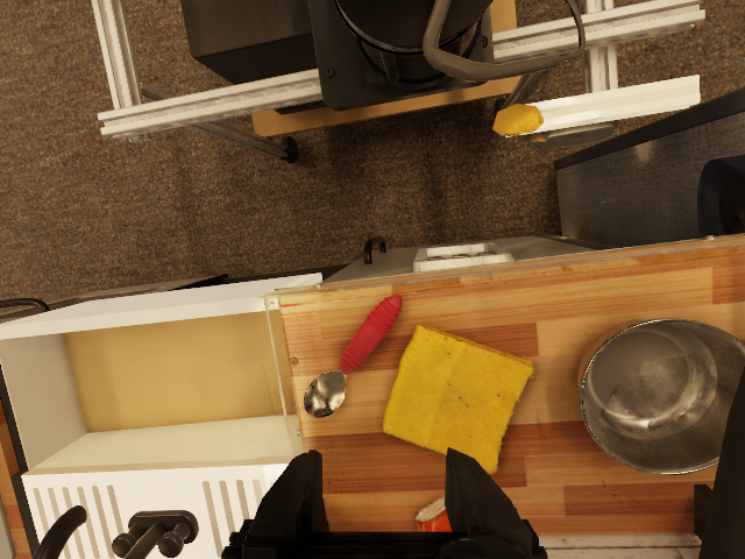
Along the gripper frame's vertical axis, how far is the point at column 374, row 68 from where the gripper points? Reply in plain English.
Go 22.1 cm up.
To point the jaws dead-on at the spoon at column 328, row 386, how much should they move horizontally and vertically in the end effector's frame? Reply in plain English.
You'd move 4.4 cm left and 3.4 cm down.
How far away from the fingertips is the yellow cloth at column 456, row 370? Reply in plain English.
Close to 19.0 cm.
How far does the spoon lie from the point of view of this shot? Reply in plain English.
Depth: 38.5 cm.
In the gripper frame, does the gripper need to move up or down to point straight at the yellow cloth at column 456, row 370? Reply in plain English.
Shift down.
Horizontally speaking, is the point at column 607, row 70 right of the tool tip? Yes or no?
yes
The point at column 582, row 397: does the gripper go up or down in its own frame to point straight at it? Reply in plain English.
You'd move down.
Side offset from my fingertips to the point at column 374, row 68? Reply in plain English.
Around 0.3 cm left.
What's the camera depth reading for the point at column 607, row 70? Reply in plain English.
It's about 33.9 cm away.
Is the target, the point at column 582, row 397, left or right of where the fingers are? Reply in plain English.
Right for the point at column 582, row 397.
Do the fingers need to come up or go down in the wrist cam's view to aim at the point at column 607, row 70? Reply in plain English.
The gripper should go up.
